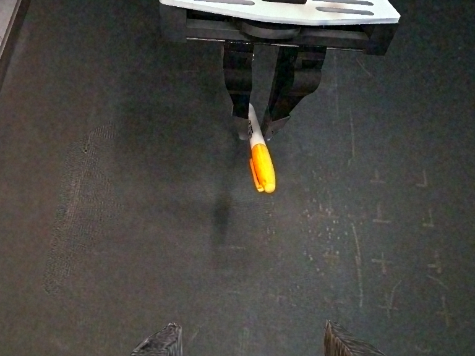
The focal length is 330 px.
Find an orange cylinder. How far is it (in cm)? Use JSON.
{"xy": [264, 161], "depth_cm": 24.7}
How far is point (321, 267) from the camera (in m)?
0.319
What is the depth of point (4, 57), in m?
0.396
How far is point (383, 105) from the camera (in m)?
0.380
